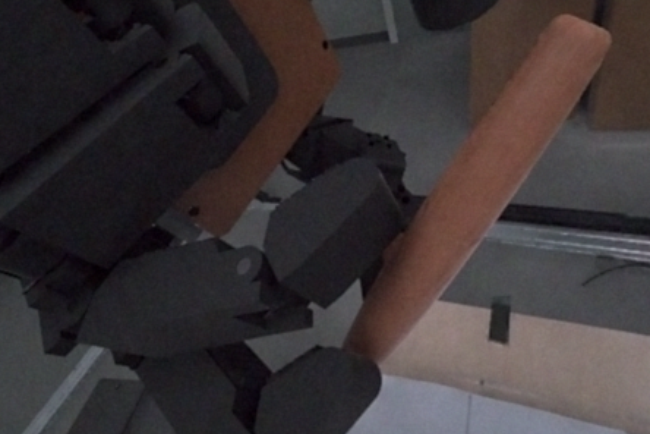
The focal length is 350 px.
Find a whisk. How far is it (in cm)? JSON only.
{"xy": [396, 315], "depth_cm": 9.4}
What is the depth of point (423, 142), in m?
1.666
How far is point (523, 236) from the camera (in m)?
1.131
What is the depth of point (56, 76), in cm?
7.1
